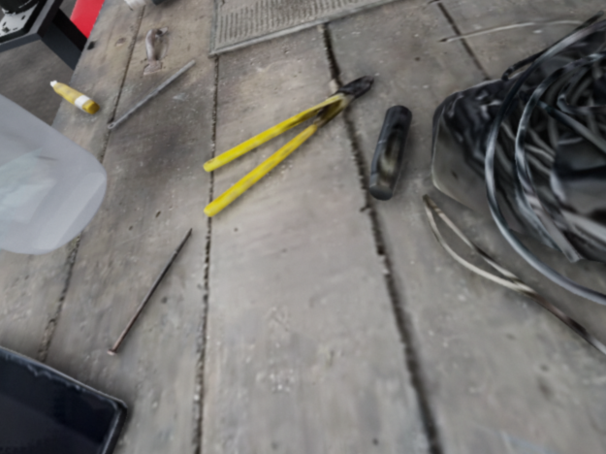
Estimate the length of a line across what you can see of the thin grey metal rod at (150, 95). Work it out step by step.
Physical size ~ 13.3 cm
Edges: (108, 128), (195, 61)
Apparent size = sqrt((195 - 108)**2 + (128 - 61)**2) = 110 px
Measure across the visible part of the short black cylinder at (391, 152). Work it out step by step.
Physical size ~ 2.3 cm
Edges: (375, 149), (404, 155)
Apparent size = sqrt((404 - 375)**2 + (155 - 149)**2) = 30 px
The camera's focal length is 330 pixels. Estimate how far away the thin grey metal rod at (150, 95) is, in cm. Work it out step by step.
Distance = focal length * physical size / apparent size = 330 * 13.3 / 110 = 39.9 cm
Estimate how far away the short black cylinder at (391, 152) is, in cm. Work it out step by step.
Distance = focal length * physical size / apparent size = 330 * 2.3 / 30 = 25.3 cm
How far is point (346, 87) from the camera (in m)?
0.33
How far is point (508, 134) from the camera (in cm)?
23.0
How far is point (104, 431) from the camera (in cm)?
21.6
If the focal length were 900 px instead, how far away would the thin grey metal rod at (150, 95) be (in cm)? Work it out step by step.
Distance = focal length * physical size / apparent size = 900 * 13.3 / 110 = 108.8 cm
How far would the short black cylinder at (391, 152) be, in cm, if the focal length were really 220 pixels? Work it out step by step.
Distance = focal length * physical size / apparent size = 220 * 2.3 / 30 = 16.9 cm
